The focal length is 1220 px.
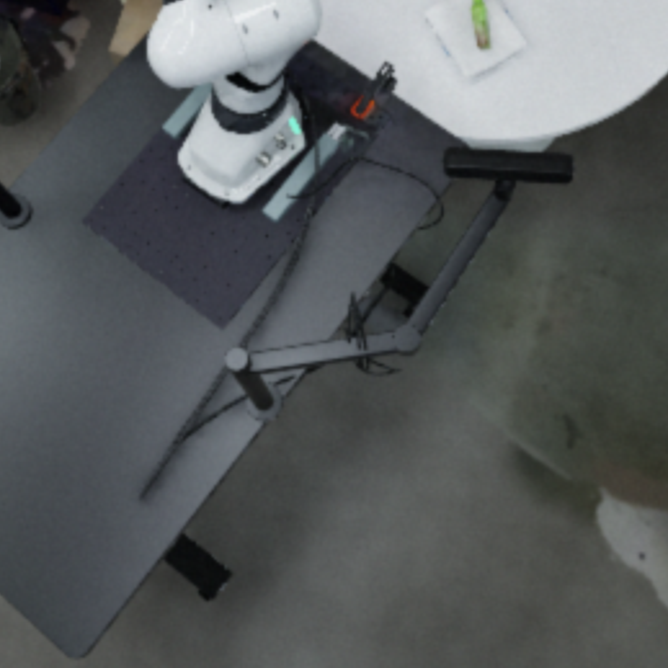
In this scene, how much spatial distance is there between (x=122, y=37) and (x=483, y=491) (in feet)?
4.322

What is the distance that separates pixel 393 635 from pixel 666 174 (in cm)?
127.3

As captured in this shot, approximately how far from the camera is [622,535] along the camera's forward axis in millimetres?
2854

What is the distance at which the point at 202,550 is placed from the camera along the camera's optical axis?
109.92 inches

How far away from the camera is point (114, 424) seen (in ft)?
6.496

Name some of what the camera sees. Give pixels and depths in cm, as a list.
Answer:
- white square sheet [470, 63]: 229.5 cm

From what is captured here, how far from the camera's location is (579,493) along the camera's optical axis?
2.876 meters

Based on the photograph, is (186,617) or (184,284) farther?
(186,617)

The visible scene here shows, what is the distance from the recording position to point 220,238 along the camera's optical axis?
202.4 cm

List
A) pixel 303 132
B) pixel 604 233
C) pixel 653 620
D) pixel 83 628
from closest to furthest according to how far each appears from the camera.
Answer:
pixel 83 628 < pixel 303 132 < pixel 653 620 < pixel 604 233

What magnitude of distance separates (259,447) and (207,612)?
1.237 feet

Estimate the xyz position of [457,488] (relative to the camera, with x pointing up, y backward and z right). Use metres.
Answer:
(-0.344, -2.892, 0.281)

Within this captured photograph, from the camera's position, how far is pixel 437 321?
297.4 centimetres

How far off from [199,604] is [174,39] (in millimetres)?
1588

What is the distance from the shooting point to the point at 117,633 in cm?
286.4

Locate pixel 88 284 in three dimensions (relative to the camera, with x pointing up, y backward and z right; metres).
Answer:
(0.083, -2.030, -0.407)

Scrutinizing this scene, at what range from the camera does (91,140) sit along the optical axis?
2.083 m

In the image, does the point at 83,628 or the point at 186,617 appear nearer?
the point at 83,628
